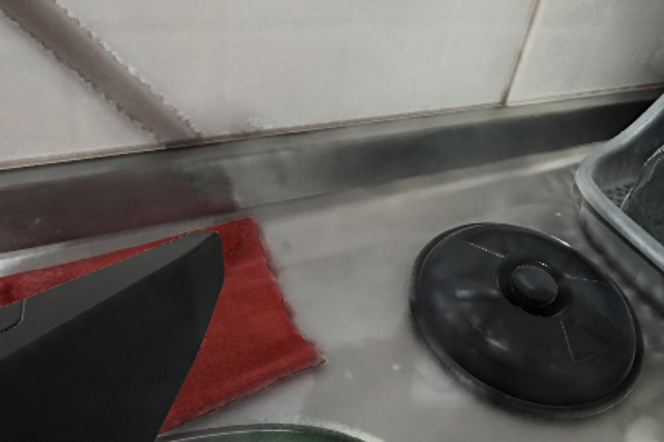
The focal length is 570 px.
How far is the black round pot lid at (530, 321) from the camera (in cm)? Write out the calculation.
Actual size ~ 14.3 cm
Edge pixels: (413, 263), (639, 376)
Apparent size = sqrt((639 - 413)**2 + (376 - 263)**2) = 253 px
Depth = focal length * actual size / apparent size = 570 * 14.3 / 253 = 32.2 cm
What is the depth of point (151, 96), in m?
0.29
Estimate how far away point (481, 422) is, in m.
0.28
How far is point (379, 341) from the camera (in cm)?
30.6
